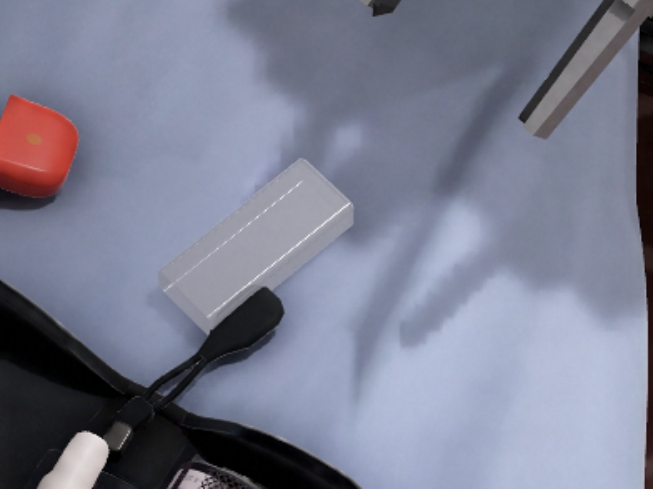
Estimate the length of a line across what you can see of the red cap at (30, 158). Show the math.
Physical span ≈ 2.9 cm
Opposite edges: (18, 194), (47, 108)
Span in the image = sqrt((47 - 18)^2 + (194 - 108)^2) = 91 px
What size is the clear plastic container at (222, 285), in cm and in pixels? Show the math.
Physical span ≈ 6.1 cm
Opposite edges: (180, 307), (333, 186)
Span in the image = sqrt((333 - 180)^2 + (307 - 186)^2) = 195 px
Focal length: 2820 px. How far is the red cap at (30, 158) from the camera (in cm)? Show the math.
Distance = focal length * physical span / span in the image = 2820 * 2.9 / 91 = 89.9 cm
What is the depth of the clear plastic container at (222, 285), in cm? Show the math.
Distance = focal length * physical span / span in the image = 2820 * 6.1 / 195 = 88.2 cm
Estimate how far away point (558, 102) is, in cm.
79.8
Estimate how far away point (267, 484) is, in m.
0.846
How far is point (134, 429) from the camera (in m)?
0.848
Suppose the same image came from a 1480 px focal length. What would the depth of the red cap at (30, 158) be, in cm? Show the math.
Distance = focal length * physical span / span in the image = 1480 * 2.9 / 91 = 47.2 cm
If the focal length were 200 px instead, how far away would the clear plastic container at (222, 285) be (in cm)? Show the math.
Distance = focal length * physical span / span in the image = 200 * 6.1 / 195 = 6.3 cm
